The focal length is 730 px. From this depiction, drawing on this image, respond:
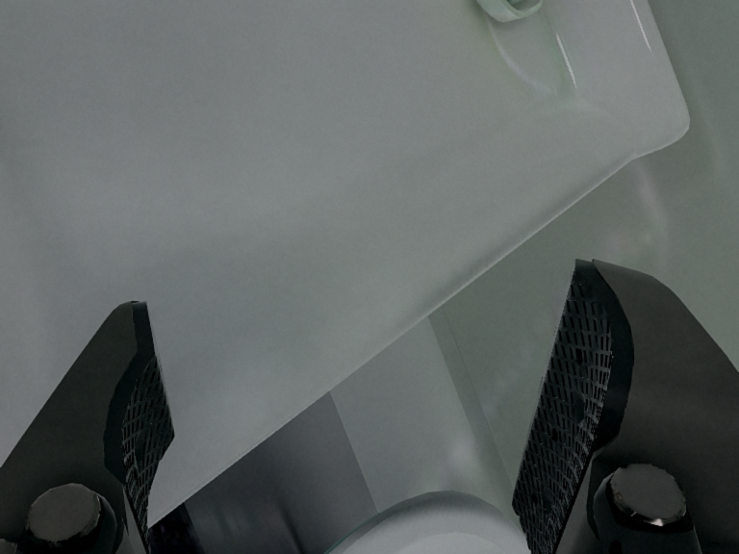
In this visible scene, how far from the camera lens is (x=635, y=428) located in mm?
86

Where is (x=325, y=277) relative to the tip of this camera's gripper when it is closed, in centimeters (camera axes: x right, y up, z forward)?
(-1.3, 0.6, 12.8)

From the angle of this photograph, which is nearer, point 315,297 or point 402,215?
point 315,297

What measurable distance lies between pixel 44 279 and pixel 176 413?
52 mm

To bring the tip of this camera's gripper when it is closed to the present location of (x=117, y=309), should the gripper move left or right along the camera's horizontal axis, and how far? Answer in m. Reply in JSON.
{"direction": "left", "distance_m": 0.038}

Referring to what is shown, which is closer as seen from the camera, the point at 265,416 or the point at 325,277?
the point at 265,416

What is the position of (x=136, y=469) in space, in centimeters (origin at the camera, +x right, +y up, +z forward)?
(-3.4, -2.8, 10.8)

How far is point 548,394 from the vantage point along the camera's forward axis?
0.378 ft

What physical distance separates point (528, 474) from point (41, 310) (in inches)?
5.31

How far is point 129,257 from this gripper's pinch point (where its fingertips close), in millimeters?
117

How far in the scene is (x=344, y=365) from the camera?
0.249 metres

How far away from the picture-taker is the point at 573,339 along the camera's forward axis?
103 millimetres

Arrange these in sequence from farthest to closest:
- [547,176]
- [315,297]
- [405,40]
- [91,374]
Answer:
[547,176] → [405,40] → [315,297] → [91,374]

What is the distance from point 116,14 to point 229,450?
5.86 inches

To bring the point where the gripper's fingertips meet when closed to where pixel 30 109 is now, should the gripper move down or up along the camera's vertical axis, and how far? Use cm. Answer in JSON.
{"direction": "up", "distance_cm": 5.5}

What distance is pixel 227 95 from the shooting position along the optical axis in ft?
0.896

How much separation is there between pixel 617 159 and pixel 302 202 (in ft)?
0.923

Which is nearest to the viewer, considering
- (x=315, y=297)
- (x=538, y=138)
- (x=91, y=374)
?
(x=91, y=374)

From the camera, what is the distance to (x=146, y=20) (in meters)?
0.253

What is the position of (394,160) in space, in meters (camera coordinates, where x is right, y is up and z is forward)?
(0.012, 0.055, 0.343)

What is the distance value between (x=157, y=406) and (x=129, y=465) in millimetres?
15

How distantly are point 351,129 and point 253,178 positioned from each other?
0.069 meters

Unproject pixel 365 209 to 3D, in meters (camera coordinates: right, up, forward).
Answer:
(-0.002, 0.029, 0.308)

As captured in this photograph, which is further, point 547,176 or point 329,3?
point 547,176

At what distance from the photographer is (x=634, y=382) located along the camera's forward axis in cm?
8.6

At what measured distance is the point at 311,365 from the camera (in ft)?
0.777

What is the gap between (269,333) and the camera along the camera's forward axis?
0.231 m
